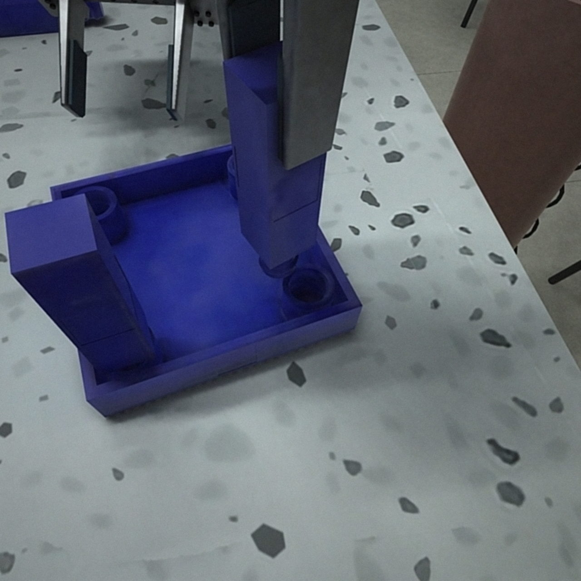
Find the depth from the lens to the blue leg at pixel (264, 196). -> approx. 19.6cm
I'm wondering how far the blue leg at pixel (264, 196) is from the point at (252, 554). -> approx. 18.0cm
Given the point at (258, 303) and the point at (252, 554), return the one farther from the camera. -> the point at (258, 303)
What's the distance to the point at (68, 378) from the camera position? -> approx. 27.5cm
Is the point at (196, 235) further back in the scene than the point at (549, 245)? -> no
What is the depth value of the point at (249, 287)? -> approx. 30.6cm
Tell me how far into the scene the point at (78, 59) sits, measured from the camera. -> approx. 30.4cm
